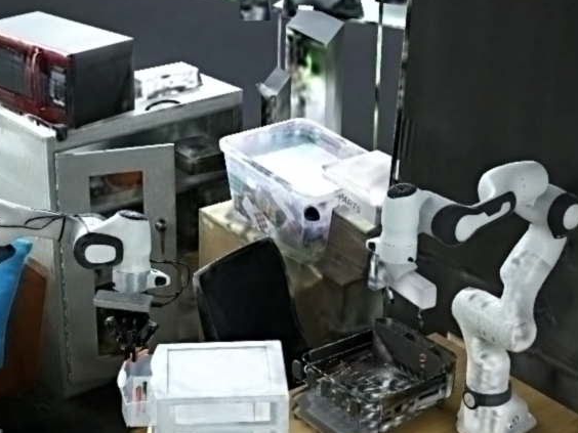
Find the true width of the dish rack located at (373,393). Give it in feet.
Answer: Approx. 1.5 feet
